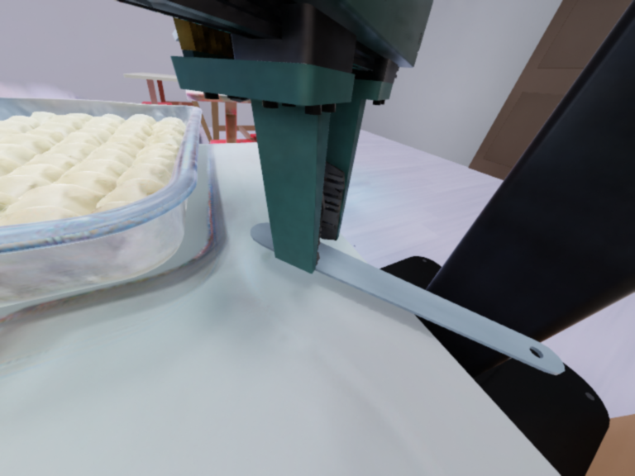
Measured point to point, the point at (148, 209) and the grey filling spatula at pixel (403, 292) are 12.6 centimetres apart.
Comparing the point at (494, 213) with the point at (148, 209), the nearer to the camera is the point at (148, 209).
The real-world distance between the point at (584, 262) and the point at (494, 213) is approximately 8.6 centimetres.
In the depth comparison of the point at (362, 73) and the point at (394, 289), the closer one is the point at (362, 73).
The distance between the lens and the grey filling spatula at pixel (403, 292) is 10.1 centimetres.
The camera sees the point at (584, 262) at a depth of 18.9 centimetres.
